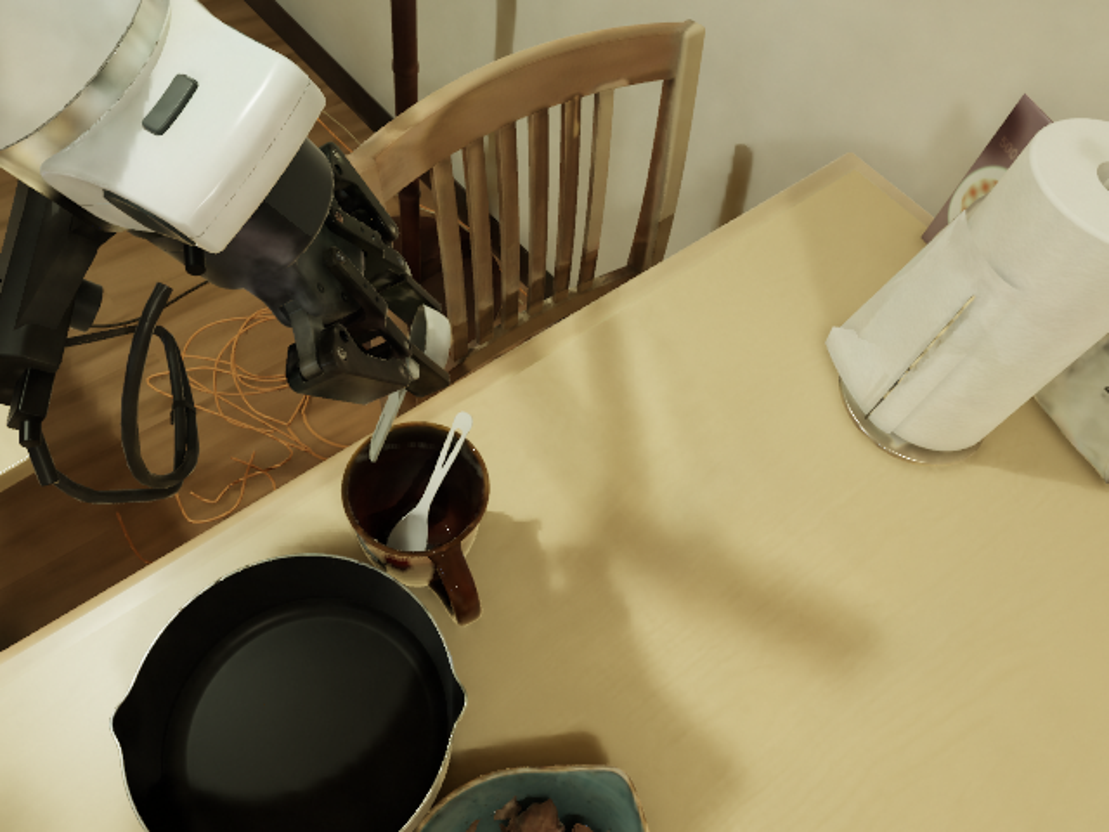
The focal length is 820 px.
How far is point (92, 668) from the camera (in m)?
0.599
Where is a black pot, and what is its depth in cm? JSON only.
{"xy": [300, 647], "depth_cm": 62.3}
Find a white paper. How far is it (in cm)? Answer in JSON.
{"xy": [915, 290], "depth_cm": 71.6}
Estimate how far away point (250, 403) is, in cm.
159.6
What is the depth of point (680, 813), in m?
0.600
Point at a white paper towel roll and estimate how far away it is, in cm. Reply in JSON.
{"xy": [1045, 226], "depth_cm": 57.8}
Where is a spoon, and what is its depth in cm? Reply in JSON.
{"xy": [413, 529], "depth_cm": 64.9}
